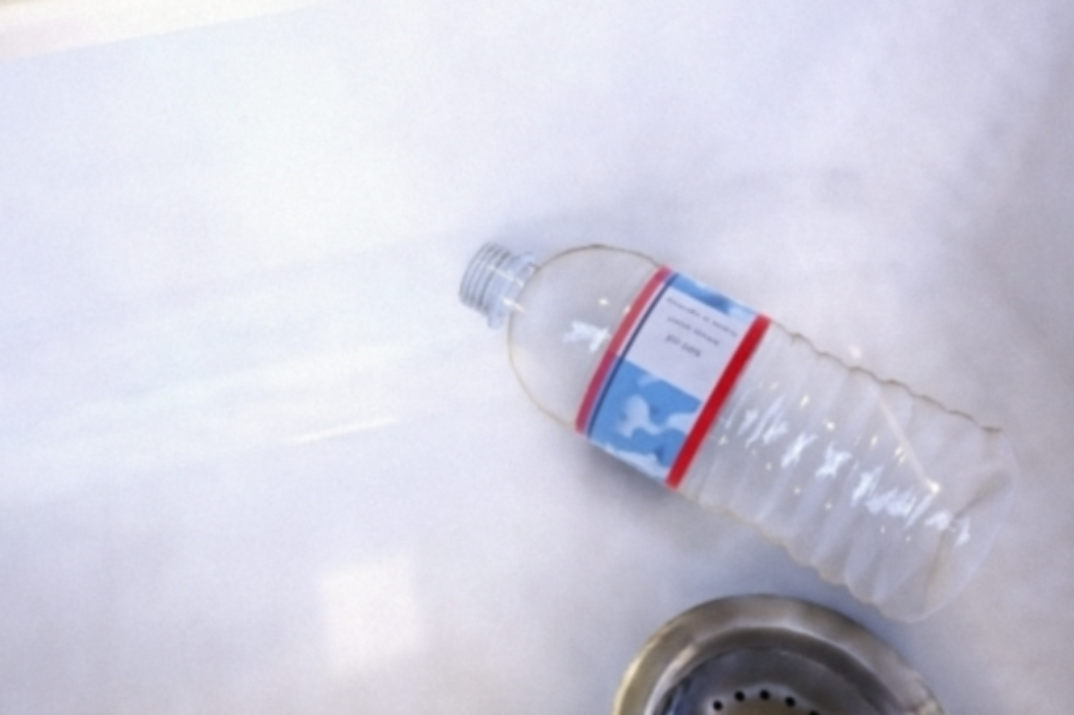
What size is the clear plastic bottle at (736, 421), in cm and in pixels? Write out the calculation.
True size ≈ 18.7 cm
Edges: (460, 286), (993, 548)
Size in pixels = √((993 - 460)² + (548 - 286)²) = 594 px
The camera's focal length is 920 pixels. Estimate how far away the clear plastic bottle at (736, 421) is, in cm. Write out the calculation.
Distance from the camera = focal length · true size / size in pixels = 920 · 18.7 / 594 = 29.0 cm
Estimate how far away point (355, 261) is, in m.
0.344
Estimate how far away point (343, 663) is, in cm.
31.1
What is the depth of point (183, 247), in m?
0.323
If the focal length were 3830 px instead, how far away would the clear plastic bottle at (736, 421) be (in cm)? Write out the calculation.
Distance from the camera = focal length · true size / size in pixels = 3830 · 18.7 / 594 = 120.6 cm
